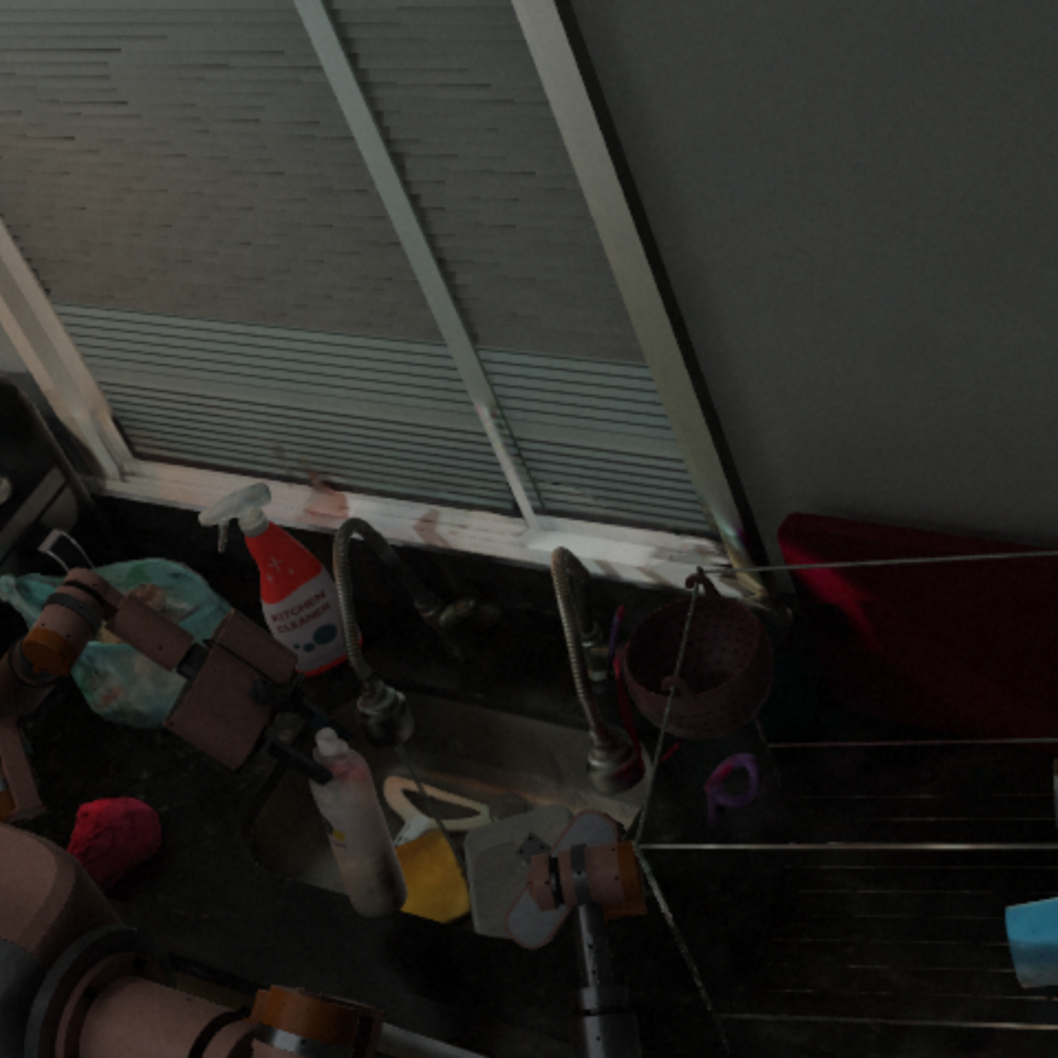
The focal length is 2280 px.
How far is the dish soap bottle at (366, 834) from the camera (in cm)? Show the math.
True size ≈ 5.9 cm
Opposite edges: (332, 846), (387, 828)
Size in the image = √((387 - 332)² + (846 - 828)²) = 58 px
Depth = focal length × true size / size in the image = 2280 × 5.9 / 58 = 231.9 cm
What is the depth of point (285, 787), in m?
2.70
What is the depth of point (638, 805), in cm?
260.8
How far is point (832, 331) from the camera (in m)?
2.09
